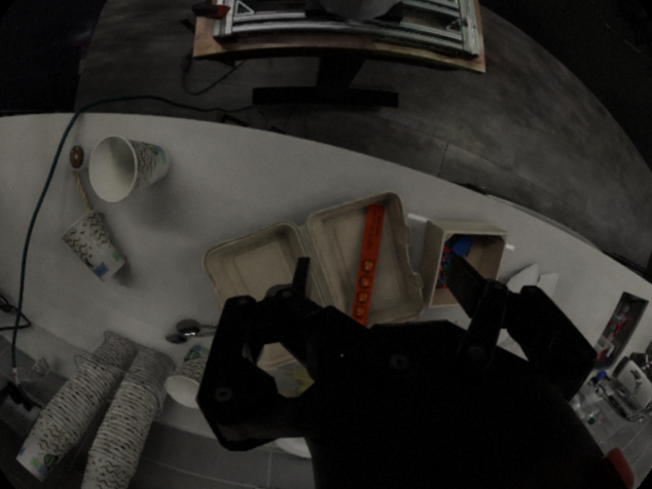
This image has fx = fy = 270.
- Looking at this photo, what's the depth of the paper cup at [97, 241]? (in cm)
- About 34.7 centimetres from the camera.
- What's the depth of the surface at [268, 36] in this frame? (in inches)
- It's roughly 15.5 inches from the lens.
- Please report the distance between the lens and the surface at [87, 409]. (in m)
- Roughly 0.296 metres from the viewpoint.
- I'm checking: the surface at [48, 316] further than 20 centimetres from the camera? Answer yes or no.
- Yes.
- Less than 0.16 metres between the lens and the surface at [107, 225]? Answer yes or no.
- No.
